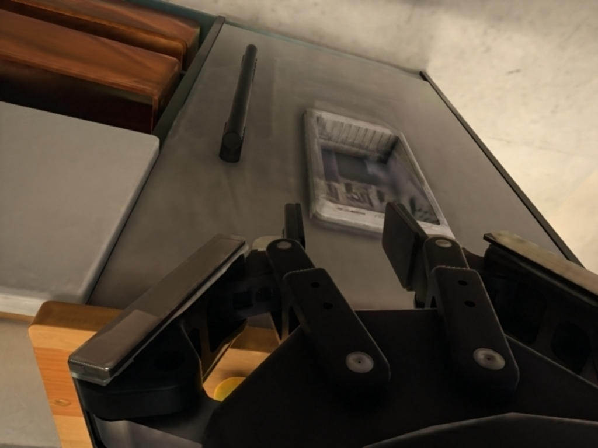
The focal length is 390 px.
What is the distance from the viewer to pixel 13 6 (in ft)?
1.80

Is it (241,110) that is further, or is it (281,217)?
(241,110)

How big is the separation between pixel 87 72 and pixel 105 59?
38mm

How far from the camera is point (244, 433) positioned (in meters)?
0.07

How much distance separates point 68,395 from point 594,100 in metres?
0.87

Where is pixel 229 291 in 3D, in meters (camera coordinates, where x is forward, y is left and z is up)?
(0.118, 0.021, -0.020)

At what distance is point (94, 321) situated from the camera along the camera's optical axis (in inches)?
6.15

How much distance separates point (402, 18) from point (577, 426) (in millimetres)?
672

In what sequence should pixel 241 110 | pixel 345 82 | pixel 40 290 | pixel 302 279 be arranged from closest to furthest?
pixel 302 279, pixel 40 290, pixel 241 110, pixel 345 82

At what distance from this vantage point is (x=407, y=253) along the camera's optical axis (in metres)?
0.14

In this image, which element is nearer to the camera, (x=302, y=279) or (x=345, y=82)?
(x=302, y=279)

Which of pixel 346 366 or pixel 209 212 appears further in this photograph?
pixel 209 212

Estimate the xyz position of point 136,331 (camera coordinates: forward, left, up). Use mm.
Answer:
(82, 34, -22)

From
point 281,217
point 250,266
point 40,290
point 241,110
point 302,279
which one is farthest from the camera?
point 241,110

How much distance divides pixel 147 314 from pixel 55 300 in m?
0.10

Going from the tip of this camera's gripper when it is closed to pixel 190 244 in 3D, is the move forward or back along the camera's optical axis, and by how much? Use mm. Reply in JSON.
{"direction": "forward", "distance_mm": 41}

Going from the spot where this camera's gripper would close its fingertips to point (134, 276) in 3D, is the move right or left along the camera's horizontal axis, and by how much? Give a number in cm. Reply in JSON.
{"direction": "left", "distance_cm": 9.8}

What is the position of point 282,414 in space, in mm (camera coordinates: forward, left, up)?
(72, 3, -35)

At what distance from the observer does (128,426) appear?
0.08m

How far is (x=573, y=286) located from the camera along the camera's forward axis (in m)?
0.10

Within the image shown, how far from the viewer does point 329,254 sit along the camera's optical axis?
0.24m

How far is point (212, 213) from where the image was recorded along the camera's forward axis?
0.24 meters

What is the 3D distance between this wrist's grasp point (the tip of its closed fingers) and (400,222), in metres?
0.03

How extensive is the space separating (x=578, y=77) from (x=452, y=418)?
0.81m

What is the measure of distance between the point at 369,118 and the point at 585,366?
0.37 m

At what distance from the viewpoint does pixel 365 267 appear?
241mm

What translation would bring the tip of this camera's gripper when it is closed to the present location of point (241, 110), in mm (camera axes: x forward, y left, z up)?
(111, 61, 81)
